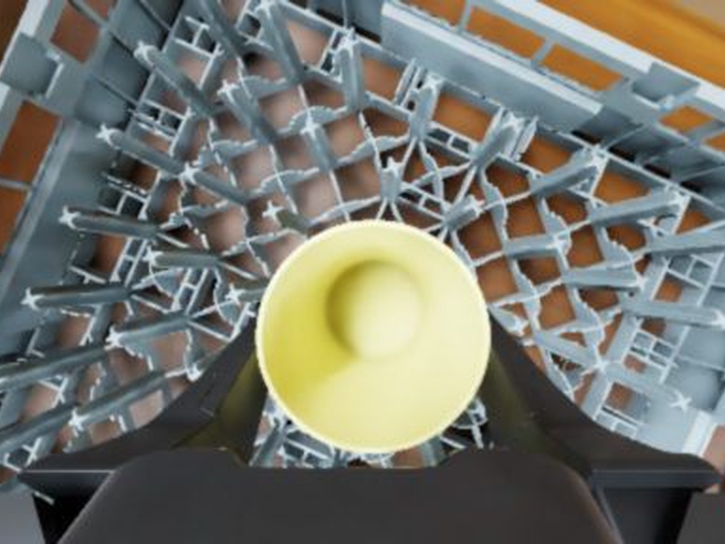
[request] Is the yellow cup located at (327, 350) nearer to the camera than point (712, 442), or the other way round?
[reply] yellow cup located at (327, 350)
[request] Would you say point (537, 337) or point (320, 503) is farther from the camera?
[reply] point (537, 337)
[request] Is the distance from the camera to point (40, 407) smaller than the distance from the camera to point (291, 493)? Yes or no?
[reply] no
